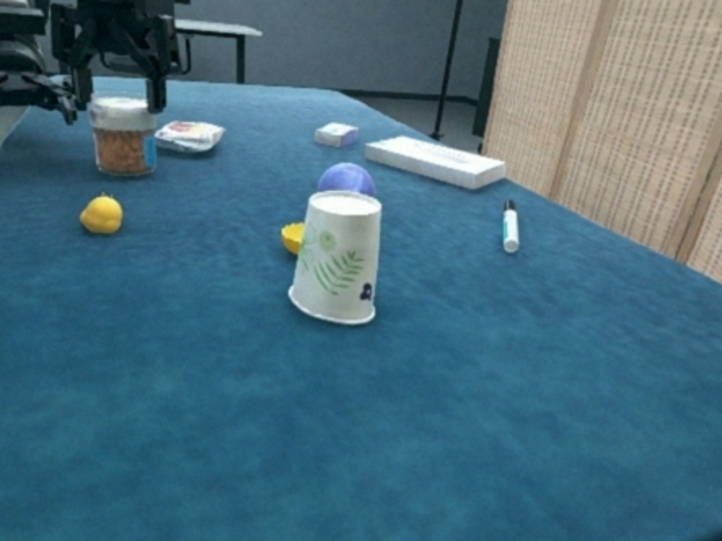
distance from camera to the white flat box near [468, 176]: 29.4 inches
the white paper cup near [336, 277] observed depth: 15.2 inches
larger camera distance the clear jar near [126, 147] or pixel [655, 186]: Pixel [655, 186]
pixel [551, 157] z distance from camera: 60.8 inches
